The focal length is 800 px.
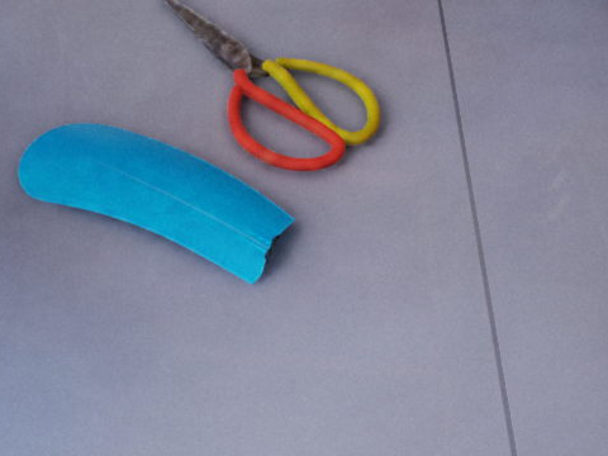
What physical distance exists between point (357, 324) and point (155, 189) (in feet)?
0.471

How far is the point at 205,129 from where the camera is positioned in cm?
52.5

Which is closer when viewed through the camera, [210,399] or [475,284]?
[210,399]

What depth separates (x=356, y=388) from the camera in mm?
422

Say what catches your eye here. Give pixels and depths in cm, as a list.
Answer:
- blue plastic fan blade [240,246]: 45.9 cm

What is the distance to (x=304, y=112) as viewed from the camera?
1.776 feet

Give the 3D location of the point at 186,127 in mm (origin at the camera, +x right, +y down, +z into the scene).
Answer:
(-77, -66, 524)

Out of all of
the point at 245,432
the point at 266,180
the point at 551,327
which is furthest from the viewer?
the point at 266,180

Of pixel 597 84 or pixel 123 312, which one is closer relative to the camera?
pixel 123 312

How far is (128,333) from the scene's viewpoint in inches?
16.69

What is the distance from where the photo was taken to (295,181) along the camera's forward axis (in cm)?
50.7

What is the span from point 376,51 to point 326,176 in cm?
13.8

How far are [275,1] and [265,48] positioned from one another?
58mm

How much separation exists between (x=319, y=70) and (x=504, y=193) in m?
0.156

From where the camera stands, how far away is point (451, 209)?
0.510m

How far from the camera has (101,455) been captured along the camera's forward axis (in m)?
0.382

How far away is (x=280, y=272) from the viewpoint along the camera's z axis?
46.2 centimetres

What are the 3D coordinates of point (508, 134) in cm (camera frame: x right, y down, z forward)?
(14.4, -6.5, 56.1)
